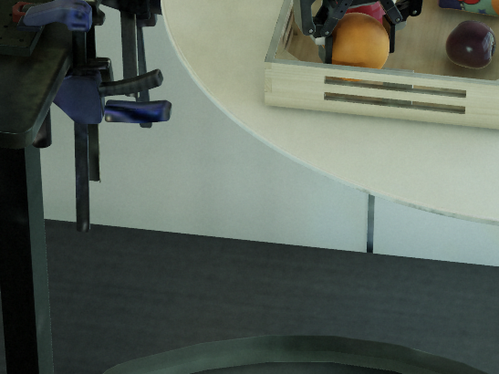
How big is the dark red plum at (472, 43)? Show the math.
Actual size ≈ 5.4 cm
Edges: (447, 36), (495, 51)
Size in the image = √((495 - 447)² + (51 - 36)²) = 50 px
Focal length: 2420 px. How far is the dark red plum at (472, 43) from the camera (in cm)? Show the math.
Distance = focal length × actual size / size in the image = 2420 × 5.4 / 50 = 261.4 cm
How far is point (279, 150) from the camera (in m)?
2.480
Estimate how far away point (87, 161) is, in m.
2.838
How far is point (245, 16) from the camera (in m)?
2.688
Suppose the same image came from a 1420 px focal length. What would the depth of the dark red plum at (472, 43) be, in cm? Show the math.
Distance = focal length × actual size / size in the image = 1420 × 5.4 / 50 = 153.4 cm
